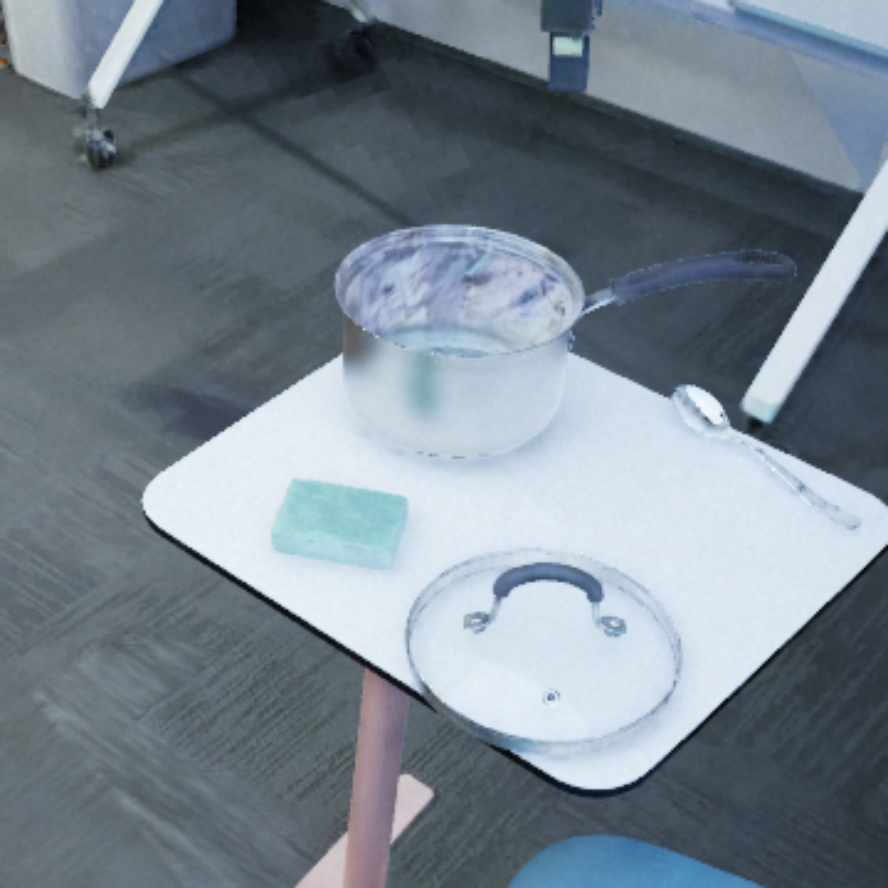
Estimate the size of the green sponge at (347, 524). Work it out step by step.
Real span ≈ 8.2 cm
Edges: (278, 512), (401, 534)
Apparent span = sqrt((401 - 278)^2 + (534 - 512)^2) = 125 px
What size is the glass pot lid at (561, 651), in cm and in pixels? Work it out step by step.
Real span ≈ 16.6 cm
Edges: (407, 651), (682, 651)
Apparent span = 682 - 407 = 275 px
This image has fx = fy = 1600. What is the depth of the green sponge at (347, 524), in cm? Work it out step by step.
Distance from the camera = focal length * real span / apparent span = 1600 * 8.2 / 125 = 105.0 cm
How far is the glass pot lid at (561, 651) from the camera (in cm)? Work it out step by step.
Distance from the camera = focal length * real span / apparent span = 1600 * 16.6 / 275 = 96.6 cm
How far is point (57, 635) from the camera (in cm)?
185.4
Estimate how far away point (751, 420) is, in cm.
208.0
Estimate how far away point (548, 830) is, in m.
1.656
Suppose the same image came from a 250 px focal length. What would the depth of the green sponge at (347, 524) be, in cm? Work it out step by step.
Distance from the camera = focal length * real span / apparent span = 250 * 8.2 / 125 = 16.4 cm
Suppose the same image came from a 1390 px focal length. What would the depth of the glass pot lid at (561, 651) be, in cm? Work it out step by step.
Distance from the camera = focal length * real span / apparent span = 1390 * 16.6 / 275 = 83.9 cm
